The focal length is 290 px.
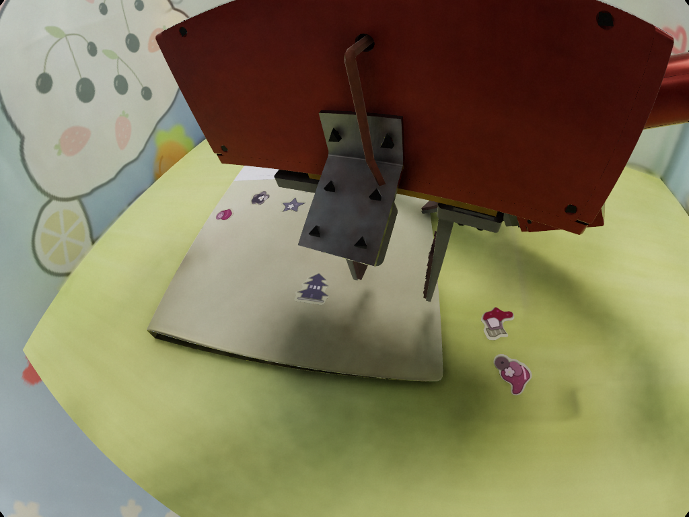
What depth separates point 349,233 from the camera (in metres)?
0.092

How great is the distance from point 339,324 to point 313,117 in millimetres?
159

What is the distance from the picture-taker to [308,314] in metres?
0.224

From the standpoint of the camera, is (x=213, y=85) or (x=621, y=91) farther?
(x=213, y=85)

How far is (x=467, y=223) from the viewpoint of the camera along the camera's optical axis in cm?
10.6

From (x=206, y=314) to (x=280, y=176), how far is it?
0.509 ft

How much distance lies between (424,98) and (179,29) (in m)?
0.090

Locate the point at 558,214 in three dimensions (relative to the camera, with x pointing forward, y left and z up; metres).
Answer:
(0.078, -0.070, 0.014)

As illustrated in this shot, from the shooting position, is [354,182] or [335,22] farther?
[354,182]

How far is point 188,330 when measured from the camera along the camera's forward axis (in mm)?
217

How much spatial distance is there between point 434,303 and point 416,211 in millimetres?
117

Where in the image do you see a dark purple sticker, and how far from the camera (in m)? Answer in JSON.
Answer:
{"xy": [309, 289], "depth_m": 0.239}

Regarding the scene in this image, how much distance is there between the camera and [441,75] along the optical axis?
0.062 meters

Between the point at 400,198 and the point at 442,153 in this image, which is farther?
the point at 400,198

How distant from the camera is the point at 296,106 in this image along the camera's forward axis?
8.9 centimetres

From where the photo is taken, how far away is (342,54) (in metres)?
0.067

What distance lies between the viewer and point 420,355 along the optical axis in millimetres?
196

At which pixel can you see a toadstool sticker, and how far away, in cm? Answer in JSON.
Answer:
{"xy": [498, 317], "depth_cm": 21.2}

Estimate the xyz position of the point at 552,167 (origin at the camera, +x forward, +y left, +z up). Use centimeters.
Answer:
(6.7, -6.0, 2.6)
